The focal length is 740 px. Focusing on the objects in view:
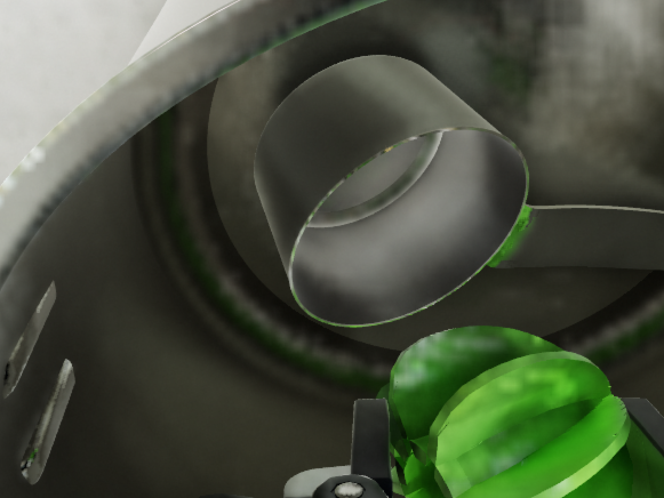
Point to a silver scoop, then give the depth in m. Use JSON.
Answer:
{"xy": [382, 165], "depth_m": 0.176}

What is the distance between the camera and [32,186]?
0.07m

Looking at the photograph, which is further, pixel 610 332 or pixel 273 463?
pixel 610 332

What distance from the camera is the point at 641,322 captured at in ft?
0.69

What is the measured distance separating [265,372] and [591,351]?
96mm

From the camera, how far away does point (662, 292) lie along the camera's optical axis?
204 mm

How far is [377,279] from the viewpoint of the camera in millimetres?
173

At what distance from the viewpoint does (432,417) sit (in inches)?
5.69

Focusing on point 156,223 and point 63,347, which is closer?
point 63,347

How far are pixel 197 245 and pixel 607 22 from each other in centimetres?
11.2

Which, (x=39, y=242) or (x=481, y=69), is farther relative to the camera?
(x=481, y=69)

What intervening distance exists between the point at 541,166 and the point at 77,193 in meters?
0.11

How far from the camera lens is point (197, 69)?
0.202ft

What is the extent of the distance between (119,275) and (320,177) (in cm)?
5.6

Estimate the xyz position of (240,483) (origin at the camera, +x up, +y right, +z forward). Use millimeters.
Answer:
(-57, -22, 178)

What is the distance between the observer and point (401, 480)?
154mm

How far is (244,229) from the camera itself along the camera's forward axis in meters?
0.19

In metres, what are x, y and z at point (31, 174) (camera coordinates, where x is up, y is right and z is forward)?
(0.007, -0.027, 0.067)
